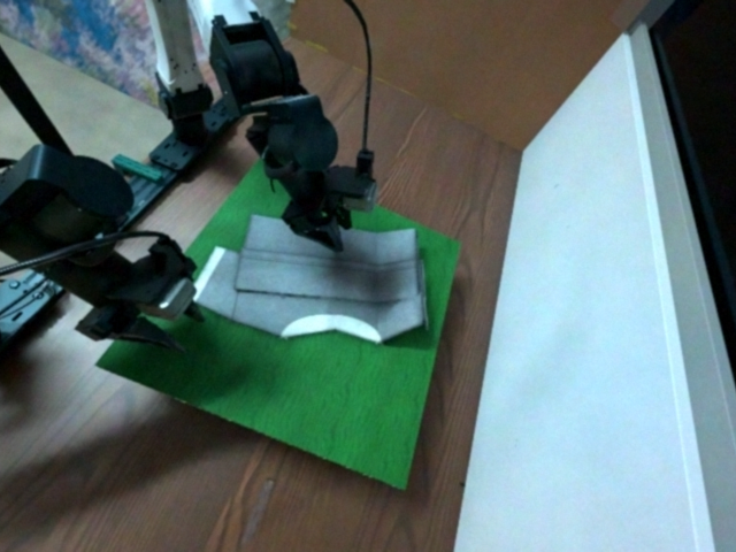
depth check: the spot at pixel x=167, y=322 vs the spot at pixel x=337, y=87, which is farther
The spot at pixel x=337, y=87 is farther.
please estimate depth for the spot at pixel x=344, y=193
42.3 centimeters from the camera.
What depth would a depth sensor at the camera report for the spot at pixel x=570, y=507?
Around 37.1 centimeters.
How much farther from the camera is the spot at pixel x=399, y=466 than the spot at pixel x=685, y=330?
Looks like 10.1 centimeters.
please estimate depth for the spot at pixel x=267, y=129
Its depth is about 37.2 centimeters.
